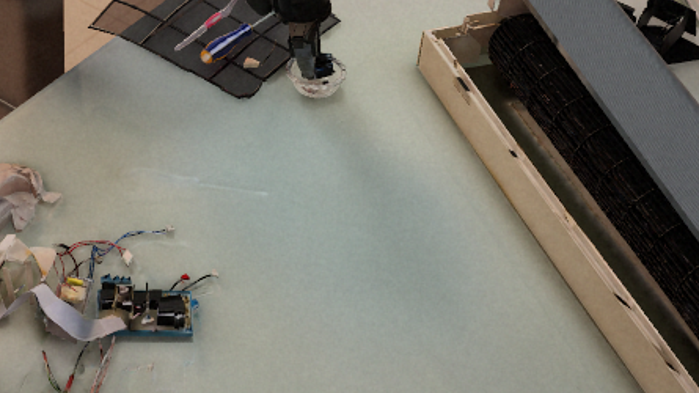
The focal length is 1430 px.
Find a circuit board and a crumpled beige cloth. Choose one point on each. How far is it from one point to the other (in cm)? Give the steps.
Circuit board: pixel (175, 318), depth ≈ 174.9 cm
Crumpled beige cloth: pixel (21, 187), depth ≈ 193.2 cm
Gap across the image ≈ 26.2 cm
Depth gap = 193.2 − 174.9 = 18.3 cm
Straight-line distance = √(gap across the image² + depth gap²) = √(26.2² + 18.3²) = 32.0 cm
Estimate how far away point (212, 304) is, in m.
1.812
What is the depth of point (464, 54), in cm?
220.1
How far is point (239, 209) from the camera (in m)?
1.950
